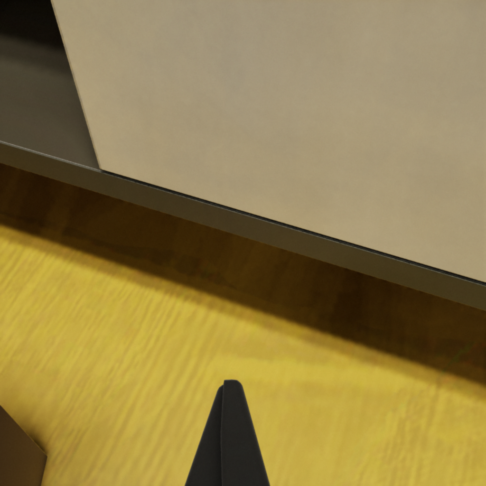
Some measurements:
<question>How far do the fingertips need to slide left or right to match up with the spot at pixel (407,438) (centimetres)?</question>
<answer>Right by 9cm</answer>
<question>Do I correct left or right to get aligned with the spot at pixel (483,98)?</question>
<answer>Right</answer>
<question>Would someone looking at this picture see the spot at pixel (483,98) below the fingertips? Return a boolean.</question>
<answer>False</answer>
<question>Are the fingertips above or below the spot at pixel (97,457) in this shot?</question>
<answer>Above</answer>
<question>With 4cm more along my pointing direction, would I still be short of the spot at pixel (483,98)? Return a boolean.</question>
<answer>True</answer>
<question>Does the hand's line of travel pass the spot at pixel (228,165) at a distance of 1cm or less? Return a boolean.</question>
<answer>False</answer>
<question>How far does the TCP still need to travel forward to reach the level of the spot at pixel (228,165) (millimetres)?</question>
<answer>~120mm</answer>
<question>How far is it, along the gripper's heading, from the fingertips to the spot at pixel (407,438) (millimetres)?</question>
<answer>~97mm</answer>
